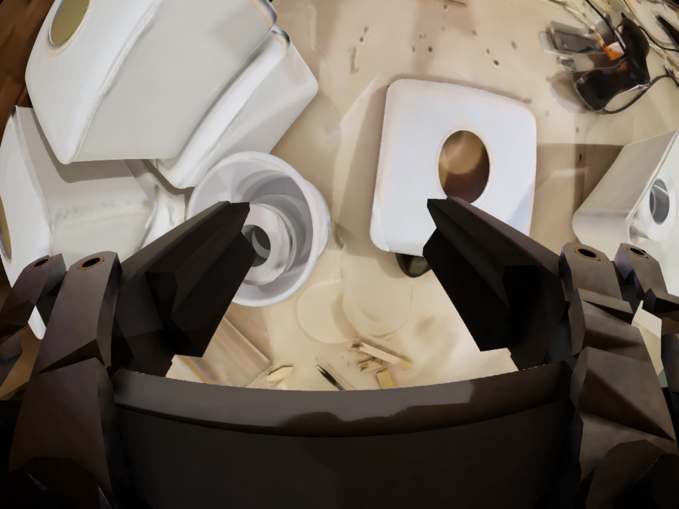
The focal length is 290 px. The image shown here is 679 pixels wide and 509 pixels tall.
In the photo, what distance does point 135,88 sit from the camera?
0.089 metres

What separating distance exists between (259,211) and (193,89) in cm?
8.5

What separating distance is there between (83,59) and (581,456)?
0.160 m

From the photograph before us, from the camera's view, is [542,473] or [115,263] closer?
[542,473]

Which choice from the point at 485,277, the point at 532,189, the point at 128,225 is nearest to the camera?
the point at 485,277

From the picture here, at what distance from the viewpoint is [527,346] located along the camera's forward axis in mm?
50

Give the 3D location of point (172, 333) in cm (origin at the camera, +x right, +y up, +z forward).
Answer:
(-3.6, -1.7, 5.5)

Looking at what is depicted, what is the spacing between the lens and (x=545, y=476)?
1.4 cm

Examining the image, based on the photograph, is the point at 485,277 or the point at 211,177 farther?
the point at 211,177

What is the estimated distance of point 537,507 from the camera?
1.4 cm

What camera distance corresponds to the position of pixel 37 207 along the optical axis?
3.34 inches

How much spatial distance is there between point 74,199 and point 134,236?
5.9 centimetres

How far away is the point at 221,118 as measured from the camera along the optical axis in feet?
0.480

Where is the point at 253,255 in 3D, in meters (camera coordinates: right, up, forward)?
(-0.031, 0.000, 0.103)

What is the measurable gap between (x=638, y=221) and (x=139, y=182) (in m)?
0.354

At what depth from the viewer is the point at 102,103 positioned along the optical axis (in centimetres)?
7.9

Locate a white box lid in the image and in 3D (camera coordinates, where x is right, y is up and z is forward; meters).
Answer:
(512, 169), at (0.122, 0.060, 0.174)

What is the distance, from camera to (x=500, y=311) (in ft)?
0.183
